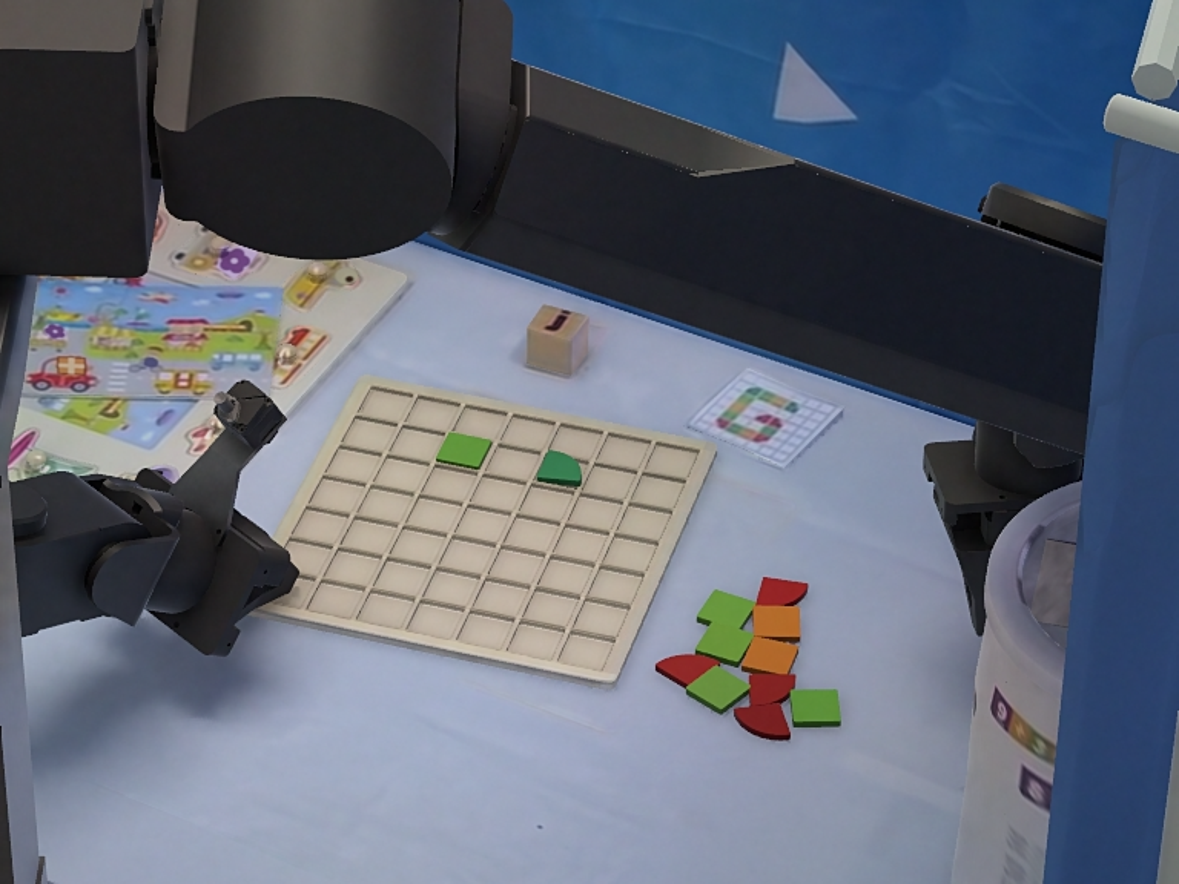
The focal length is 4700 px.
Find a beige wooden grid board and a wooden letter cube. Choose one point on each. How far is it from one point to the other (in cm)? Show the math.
Beige wooden grid board: at (393, 570), depth: about 264.1 cm
Wooden letter cube: at (547, 329), depth: about 277.5 cm
Offset across the image: about 16.3 cm
Depth offset = 277.5 - 264.1 = 13.4 cm
Distance = sqrt(offset across the image^2 + depth offset^2) = sqrt(16.3^2 + 13.4^2) = 21.1 cm
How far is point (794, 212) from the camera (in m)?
2.051
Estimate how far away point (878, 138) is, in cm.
267.9
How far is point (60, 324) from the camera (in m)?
2.806
